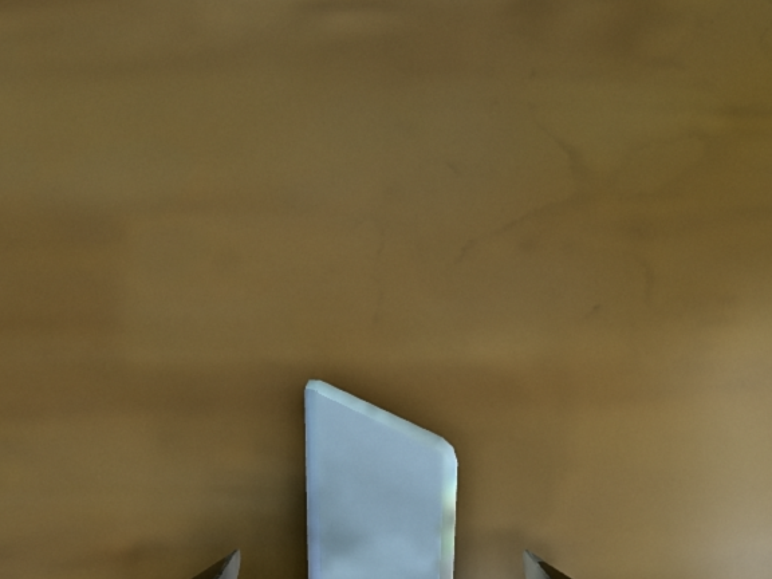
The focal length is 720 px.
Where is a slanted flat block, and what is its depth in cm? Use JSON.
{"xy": [362, 471], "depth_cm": 20.0}
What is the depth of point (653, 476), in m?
0.214
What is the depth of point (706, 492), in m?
0.213
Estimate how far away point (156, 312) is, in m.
0.224
